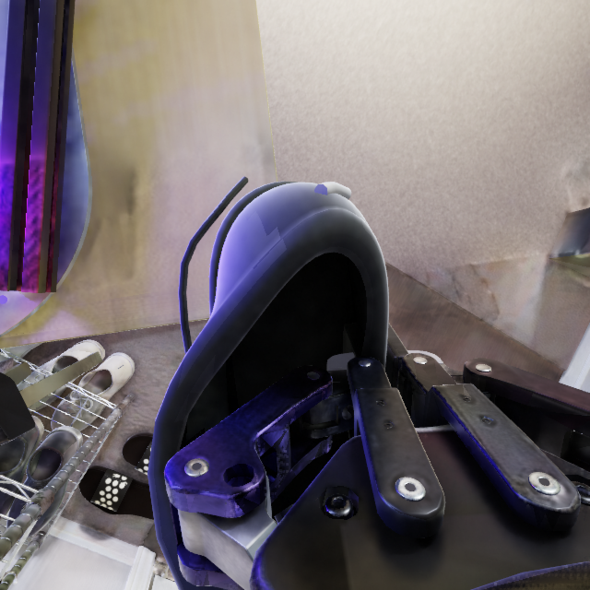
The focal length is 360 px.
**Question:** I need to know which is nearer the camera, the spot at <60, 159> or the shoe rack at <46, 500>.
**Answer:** I'd say the spot at <60, 159>.

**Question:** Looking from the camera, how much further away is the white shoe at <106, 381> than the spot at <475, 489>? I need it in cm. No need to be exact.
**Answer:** Just about 100 centimetres.

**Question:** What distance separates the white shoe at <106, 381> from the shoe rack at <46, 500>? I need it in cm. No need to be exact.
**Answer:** I get 55 centimetres.

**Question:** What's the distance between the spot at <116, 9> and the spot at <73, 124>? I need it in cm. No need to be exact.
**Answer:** Around 9 centimetres.

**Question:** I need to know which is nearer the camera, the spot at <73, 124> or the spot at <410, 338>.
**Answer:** That's the spot at <73, 124>.

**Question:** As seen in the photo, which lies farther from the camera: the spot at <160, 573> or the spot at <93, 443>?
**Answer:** The spot at <160, 573> is the farther one.

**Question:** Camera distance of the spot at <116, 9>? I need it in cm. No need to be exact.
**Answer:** Approximately 24 centimetres.

